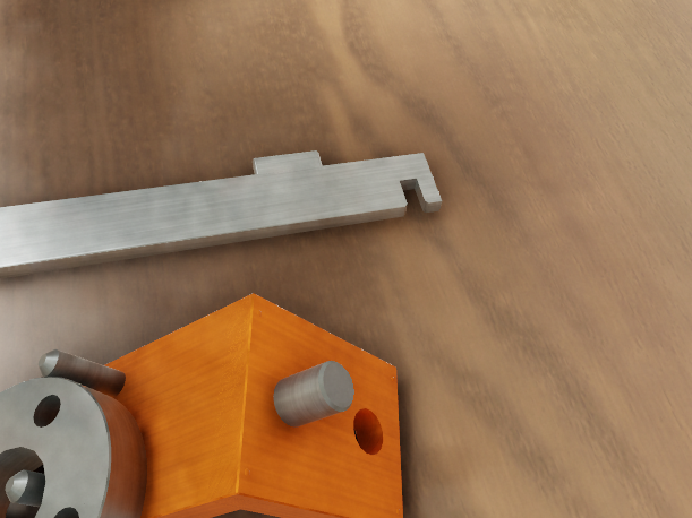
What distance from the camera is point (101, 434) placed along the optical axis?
129 millimetres

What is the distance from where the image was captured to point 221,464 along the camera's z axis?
119mm

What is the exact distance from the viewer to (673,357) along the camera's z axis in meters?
0.175

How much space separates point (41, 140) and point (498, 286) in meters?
0.142

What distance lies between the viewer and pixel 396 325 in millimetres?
179

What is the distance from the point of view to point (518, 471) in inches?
6.16

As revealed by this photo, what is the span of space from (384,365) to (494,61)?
0.136 meters

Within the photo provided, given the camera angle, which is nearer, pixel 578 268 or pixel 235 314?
pixel 235 314

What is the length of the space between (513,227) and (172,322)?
0.102m

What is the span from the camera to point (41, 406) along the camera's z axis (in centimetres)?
14.1

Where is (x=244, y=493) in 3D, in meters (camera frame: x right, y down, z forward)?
(-0.017, 0.040, 0.114)

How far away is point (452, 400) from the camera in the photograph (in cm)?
16.7

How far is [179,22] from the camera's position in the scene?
245 mm

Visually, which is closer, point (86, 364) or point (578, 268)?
point (86, 364)

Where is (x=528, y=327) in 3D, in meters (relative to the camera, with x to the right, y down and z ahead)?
(0.051, 0.019, 0.179)

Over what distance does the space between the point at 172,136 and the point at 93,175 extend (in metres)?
0.026

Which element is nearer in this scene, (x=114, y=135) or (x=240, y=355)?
(x=240, y=355)
